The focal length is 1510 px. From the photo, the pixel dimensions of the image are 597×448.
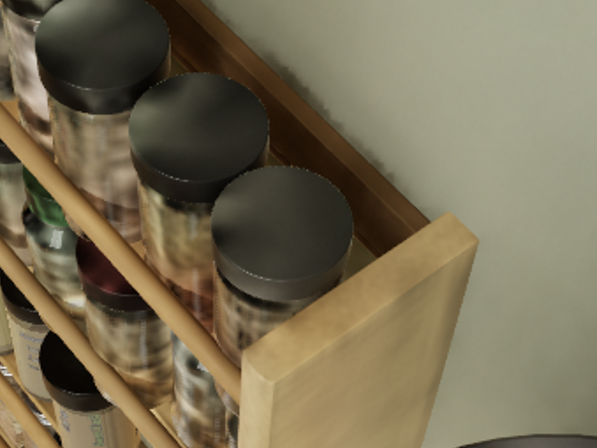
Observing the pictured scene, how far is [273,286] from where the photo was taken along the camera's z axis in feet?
1.623

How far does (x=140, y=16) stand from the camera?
55.7 centimetres

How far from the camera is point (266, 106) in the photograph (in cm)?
58.5

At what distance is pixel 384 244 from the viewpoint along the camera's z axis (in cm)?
56.5

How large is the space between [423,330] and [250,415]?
76mm

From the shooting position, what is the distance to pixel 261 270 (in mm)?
494

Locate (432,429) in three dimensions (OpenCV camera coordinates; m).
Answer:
(0.056, 0.086, 0.637)

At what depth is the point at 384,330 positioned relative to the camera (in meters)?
0.524

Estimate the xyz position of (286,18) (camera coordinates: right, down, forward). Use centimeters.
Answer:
(-0.4, -7.5, 55.5)

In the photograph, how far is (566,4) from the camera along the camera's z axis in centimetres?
42.2

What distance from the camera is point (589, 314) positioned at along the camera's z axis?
1.622ft

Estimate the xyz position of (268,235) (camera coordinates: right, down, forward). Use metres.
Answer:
(-0.010, 0.004, 0.502)

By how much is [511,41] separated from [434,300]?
0.390ft

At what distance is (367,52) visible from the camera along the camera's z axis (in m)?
0.521

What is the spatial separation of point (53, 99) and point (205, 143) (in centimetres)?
7.1
